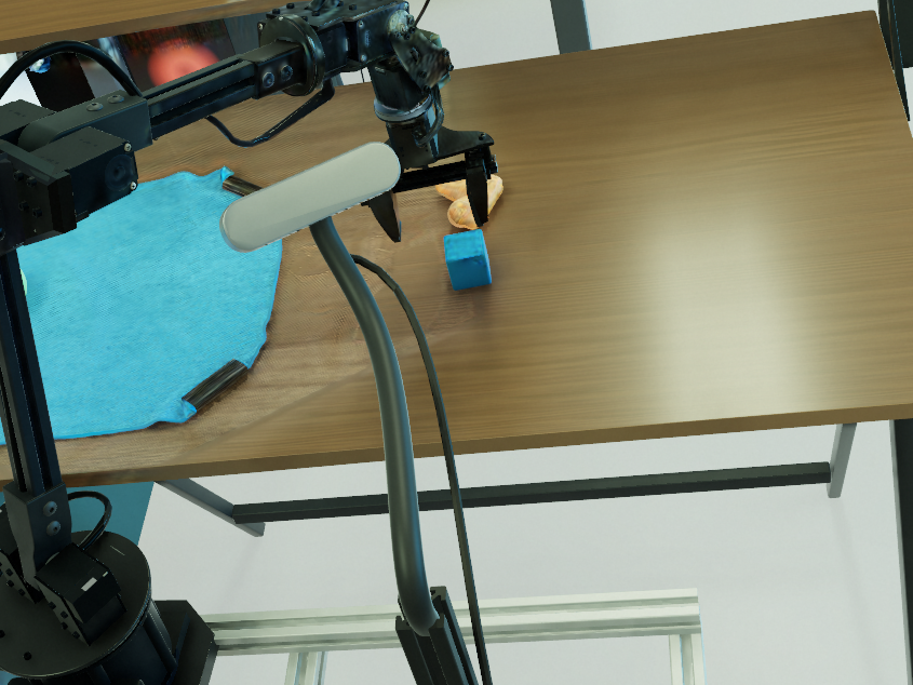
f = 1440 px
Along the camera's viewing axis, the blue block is 103.0 cm out.
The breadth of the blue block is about 3.0 cm.
